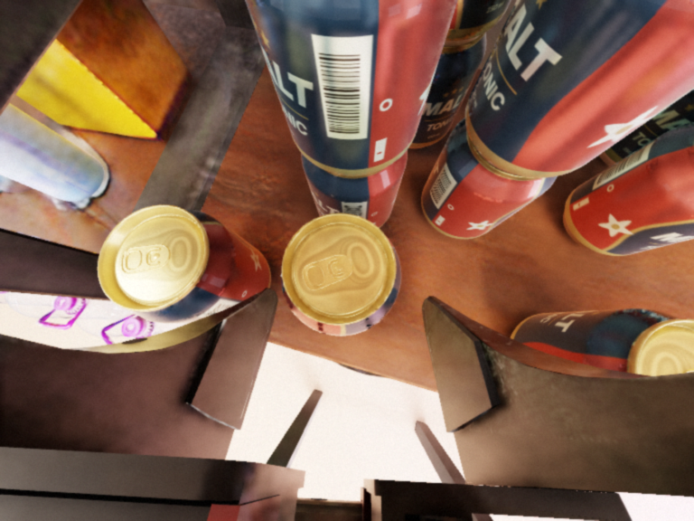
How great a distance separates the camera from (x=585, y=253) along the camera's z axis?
20.6cm

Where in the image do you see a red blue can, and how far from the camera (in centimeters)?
(342, 282), 11.8 centimeters

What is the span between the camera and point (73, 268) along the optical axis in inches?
5.63

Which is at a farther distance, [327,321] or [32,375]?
[327,321]

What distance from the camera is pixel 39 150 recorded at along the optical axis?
0.633 ft

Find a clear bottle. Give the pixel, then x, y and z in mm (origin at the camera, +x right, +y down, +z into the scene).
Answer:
(30, 165), at (-246, -74, 193)

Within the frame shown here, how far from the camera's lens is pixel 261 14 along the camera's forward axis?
0.213 ft

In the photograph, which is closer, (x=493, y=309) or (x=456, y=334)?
(x=456, y=334)

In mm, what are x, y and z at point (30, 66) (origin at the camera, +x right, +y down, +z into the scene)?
(-137, -84, 107)

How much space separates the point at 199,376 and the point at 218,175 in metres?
0.211

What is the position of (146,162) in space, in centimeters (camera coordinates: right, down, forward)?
(-20.0, -9.8, 24.7)

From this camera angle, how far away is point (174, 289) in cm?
12.1

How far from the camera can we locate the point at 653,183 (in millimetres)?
141

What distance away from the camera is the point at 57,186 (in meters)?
0.215

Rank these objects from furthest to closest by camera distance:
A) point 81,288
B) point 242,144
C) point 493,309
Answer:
point 242,144
point 493,309
point 81,288

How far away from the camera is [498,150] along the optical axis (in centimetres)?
11.1

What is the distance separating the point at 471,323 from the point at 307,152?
4.02 inches

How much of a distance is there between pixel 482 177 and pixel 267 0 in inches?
4.72

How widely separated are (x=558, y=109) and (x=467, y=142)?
0.053 metres
